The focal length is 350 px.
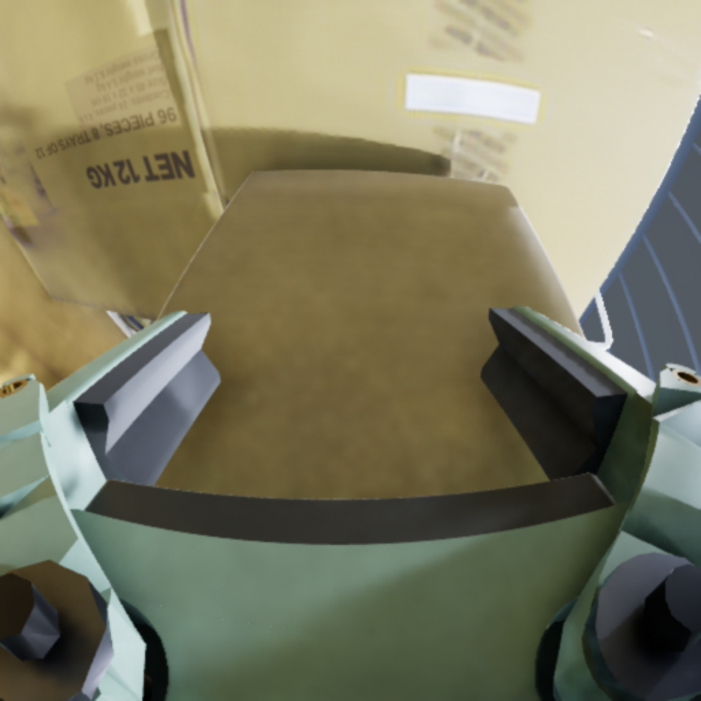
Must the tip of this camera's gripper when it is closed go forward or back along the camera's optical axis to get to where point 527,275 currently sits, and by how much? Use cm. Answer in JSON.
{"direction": "forward", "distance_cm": 3.3}

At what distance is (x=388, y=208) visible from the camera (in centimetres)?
17.1

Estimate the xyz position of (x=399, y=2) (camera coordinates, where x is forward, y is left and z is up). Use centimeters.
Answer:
(12.3, -2.7, 19.3)

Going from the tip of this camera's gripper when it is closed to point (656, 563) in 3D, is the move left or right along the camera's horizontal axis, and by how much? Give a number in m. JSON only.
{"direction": "right", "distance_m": 0.019}

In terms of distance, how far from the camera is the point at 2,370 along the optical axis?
340mm

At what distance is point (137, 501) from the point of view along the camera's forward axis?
0.087ft

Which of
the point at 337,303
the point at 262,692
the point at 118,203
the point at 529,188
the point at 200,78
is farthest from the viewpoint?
the point at 118,203

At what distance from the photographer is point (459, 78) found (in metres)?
0.161

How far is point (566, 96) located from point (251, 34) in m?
0.200

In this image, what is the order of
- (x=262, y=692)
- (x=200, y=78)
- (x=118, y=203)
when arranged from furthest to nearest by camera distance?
1. (x=118, y=203)
2. (x=200, y=78)
3. (x=262, y=692)

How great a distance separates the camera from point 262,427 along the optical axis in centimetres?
9.9

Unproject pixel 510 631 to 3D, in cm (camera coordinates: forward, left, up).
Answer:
(1.6, -1.0, -1.8)

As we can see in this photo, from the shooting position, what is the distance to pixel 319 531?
0.99 inches

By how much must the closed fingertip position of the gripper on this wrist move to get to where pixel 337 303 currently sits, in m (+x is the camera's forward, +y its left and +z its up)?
(0.022, 0.005, 0.011)

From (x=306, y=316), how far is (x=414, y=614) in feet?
0.369

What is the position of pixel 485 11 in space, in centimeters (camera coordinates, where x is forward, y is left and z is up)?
(12.0, -7.6, 19.2)

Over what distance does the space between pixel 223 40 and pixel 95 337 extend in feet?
1.982

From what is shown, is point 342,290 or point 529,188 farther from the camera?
point 529,188

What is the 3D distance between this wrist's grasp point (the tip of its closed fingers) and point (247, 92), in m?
0.180

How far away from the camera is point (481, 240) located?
6.10 inches

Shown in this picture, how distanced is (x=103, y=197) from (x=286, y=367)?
30.1 centimetres

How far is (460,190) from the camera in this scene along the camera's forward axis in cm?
18.7

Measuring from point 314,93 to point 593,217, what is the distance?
236 millimetres

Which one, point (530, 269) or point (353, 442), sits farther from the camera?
point (530, 269)

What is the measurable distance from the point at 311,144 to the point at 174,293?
0.141 meters

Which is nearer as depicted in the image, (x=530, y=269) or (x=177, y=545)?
(x=177, y=545)

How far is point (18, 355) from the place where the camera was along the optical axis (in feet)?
1.219
